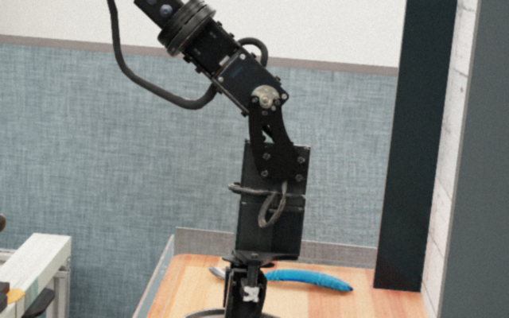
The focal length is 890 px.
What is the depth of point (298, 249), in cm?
62.9
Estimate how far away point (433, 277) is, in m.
0.816
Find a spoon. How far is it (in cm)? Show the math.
Pixel: (273, 275)
Edges: (267, 272), (349, 284)
Span in the image = √((349 - 267)² + (284 - 272)²) = 83 px
Real span ≈ 8.0 cm
Distance = focal length · real span / span in the image = 890 · 8.0 / 83 = 85.8 cm
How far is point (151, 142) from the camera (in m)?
0.963
